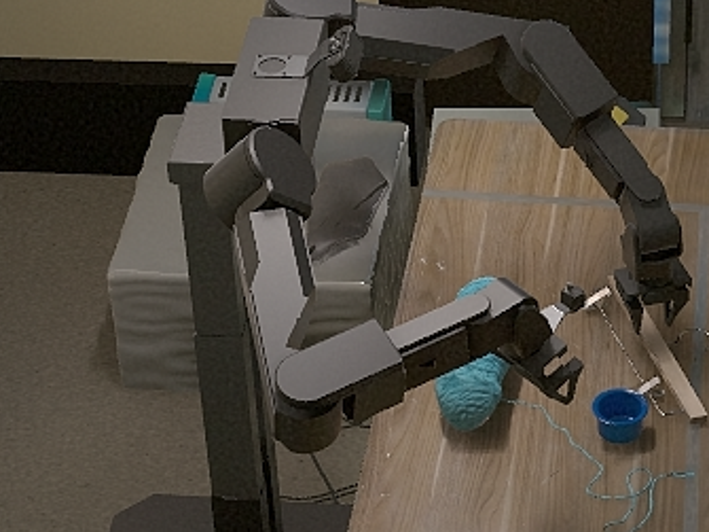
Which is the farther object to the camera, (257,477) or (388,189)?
(388,189)

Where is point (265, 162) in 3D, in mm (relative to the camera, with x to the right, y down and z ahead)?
(-121, -141, 3711)

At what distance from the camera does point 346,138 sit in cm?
563.1

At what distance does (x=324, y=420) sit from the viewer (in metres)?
3.522

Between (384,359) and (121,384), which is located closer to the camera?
(384,359)

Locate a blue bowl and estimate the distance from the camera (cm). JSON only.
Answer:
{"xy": [623, 427], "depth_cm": 396.7}

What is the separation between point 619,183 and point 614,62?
198.9 centimetres

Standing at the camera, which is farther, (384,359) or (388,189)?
(388,189)

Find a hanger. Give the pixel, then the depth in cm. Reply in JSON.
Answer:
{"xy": [661, 357], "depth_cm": 411.7}

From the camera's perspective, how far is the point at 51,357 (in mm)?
5590

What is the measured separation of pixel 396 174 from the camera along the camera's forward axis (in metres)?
5.553

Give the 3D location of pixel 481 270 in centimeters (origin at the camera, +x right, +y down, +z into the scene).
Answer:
(20.1, 0.7, 433.3)

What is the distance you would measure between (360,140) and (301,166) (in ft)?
6.105

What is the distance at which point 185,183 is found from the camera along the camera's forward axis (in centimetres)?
394.5

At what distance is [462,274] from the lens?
170.34 inches

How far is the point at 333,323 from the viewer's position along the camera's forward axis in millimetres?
5317

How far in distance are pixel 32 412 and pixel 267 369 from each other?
1.987 m

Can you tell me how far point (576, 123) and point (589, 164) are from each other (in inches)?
2.65

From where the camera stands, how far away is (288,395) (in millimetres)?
3502
